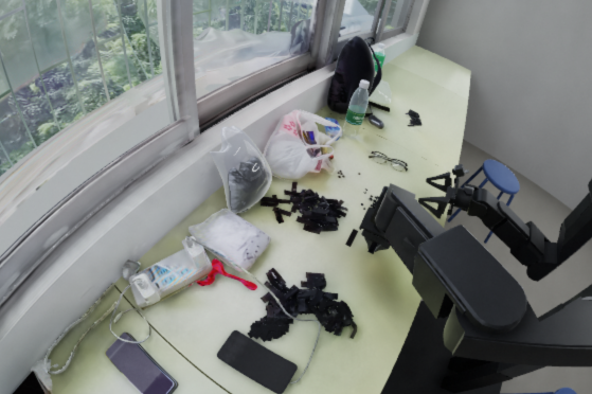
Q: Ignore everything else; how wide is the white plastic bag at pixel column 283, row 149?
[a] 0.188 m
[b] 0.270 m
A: a
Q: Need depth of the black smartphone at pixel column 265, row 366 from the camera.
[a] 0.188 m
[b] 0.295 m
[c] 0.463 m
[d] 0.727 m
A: c
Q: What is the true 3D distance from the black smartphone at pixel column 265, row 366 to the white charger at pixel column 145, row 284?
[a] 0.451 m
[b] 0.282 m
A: b
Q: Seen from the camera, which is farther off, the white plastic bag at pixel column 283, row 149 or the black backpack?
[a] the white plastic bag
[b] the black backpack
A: b
